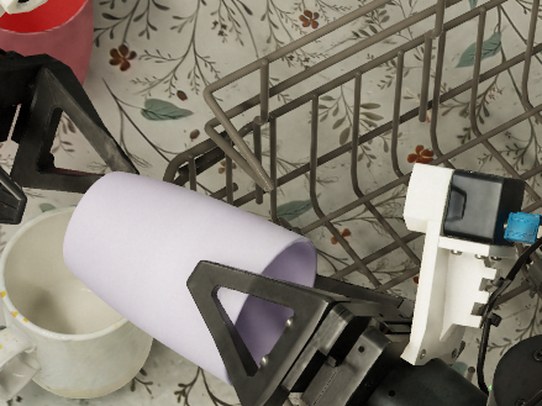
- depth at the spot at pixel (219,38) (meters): 1.68
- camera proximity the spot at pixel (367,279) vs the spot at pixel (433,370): spot at pixel (433,370)
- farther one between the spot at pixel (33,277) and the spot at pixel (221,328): spot at pixel (33,277)
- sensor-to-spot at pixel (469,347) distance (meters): 1.57
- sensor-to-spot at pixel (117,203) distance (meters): 1.20
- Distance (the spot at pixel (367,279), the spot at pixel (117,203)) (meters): 0.41
